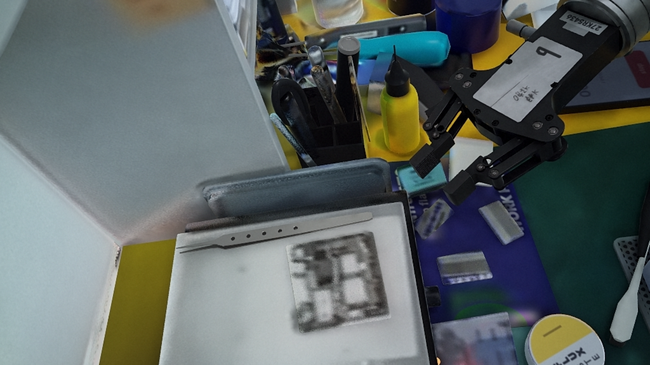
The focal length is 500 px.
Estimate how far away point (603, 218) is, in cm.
40.8
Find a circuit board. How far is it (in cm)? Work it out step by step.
Location: (353, 272)
Edges: (292, 289), (382, 275)
Size in pixels = √((382 − 292)² + (289 − 275)²) = 91 px
True size ≈ 6.5 cm
Distance = focal length × true size ÷ size in pixels = 500 × 6.5 ÷ 91 = 35.7 cm
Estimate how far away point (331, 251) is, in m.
0.373
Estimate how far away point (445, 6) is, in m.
0.519
